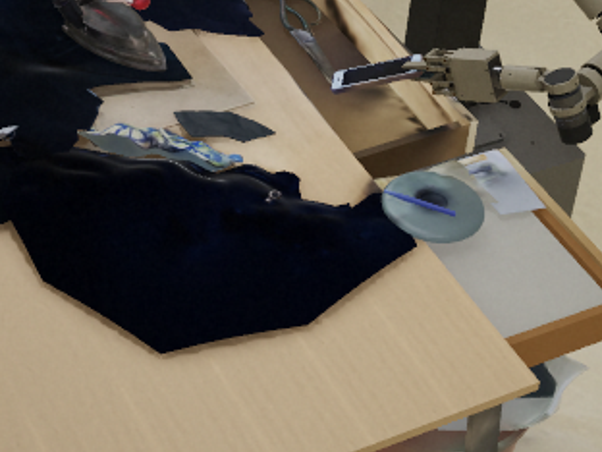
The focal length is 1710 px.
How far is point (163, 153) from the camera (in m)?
2.786
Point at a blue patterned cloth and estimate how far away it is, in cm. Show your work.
Position in the image: (180, 147)
Edges: (83, 131), (242, 159)
Span in pixels = √((242 − 83)² + (159 − 131)²) = 161 px
Physical span ≈ 25.7 cm
Distance from the camera = focal length × physical span / span in pixels = 1710 × 25.7 / 161 = 273.0 cm
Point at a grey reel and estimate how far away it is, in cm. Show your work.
Position in the image: (440, 190)
Edges: (382, 207), (484, 207)
Span in pixels = 484 − 382 = 102 px
Physical span ≈ 17.0 cm
Distance from the camera = focal length × physical span / span in pixels = 1710 × 17.0 / 102 = 285.0 cm
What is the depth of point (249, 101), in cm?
295.2
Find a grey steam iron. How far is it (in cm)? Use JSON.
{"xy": [76, 2], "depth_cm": 296.1}
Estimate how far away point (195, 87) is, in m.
2.959
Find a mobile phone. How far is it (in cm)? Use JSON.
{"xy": [369, 74], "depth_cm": 301.5}
